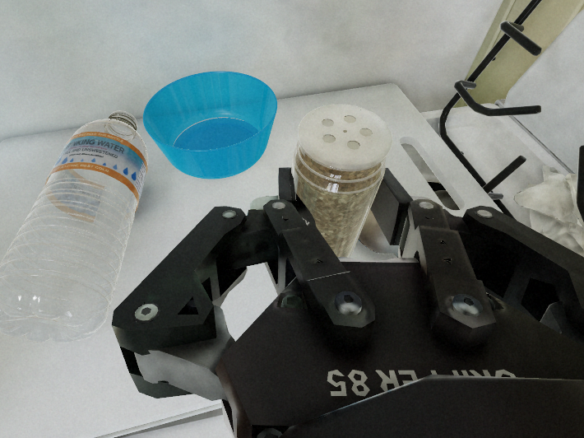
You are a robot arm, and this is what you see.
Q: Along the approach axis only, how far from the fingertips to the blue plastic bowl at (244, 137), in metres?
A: approx. 0.175 m
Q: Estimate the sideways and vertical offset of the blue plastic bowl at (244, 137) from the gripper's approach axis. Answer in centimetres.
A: left 5.8 cm and down 3.3 cm
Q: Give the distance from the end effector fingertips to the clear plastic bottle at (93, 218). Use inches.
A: approx. 6.0 in
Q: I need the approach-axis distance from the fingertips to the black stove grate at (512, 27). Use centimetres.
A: approx. 15.8 cm
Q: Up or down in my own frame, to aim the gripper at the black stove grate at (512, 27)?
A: up
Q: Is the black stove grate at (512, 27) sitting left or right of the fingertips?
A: right
